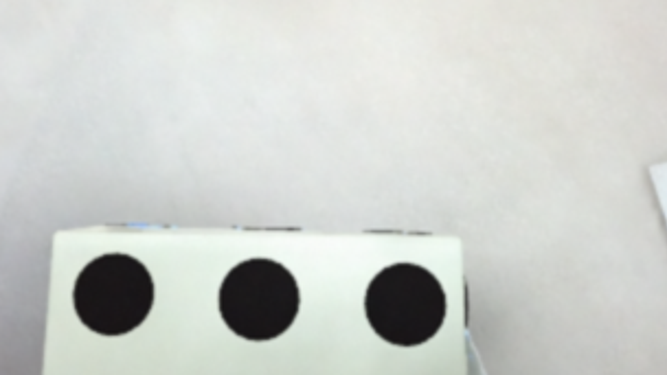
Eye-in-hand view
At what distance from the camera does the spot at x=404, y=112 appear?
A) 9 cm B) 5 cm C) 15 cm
C
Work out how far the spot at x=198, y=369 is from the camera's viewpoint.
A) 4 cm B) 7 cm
B
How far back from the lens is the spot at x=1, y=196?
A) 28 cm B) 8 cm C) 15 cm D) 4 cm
C
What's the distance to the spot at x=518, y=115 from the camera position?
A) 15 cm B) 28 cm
A
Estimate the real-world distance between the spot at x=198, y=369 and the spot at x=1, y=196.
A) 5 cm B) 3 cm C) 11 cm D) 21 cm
C
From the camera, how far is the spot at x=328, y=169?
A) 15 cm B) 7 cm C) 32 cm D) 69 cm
A
